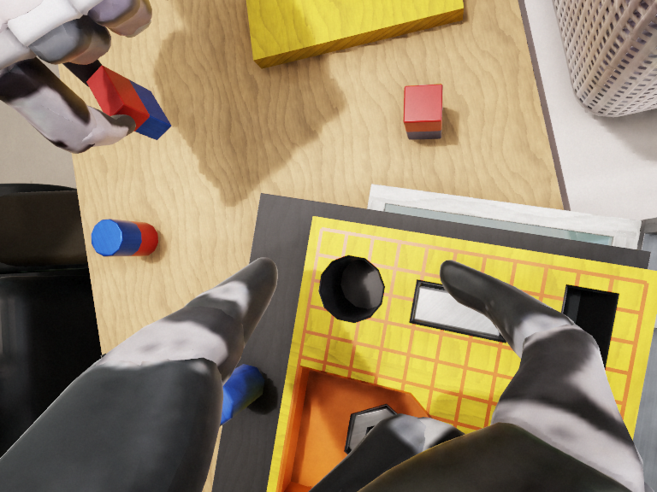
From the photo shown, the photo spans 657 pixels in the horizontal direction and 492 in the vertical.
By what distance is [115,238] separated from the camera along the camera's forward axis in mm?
237

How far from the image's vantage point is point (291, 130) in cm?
24.8

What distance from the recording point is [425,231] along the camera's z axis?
0.184 m

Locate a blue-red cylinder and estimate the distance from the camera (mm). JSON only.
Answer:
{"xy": [134, 235], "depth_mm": 246}

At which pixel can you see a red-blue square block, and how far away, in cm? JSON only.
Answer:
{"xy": [427, 105], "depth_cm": 19.8}

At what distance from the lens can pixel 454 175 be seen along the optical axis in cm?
22.6

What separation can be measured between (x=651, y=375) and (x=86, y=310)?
0.544m

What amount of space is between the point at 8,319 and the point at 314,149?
0.386 metres

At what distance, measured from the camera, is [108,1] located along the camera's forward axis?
0.132 meters

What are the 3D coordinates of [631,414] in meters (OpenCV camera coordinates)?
(0.091, 0.051, 0.133)

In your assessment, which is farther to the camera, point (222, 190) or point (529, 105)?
point (222, 190)

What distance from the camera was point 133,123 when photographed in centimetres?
20.3

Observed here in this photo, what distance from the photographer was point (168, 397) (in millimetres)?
79

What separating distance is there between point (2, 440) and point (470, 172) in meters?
0.489

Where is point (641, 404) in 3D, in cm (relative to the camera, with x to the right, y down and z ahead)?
(12.5, 6.4, 17.8)

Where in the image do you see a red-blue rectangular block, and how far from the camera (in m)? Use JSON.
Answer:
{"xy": [112, 96], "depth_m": 0.203}

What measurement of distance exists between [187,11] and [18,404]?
1.330 ft

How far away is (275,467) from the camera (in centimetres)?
16.0

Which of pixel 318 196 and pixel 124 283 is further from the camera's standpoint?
pixel 124 283

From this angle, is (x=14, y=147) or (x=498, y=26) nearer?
(x=498, y=26)
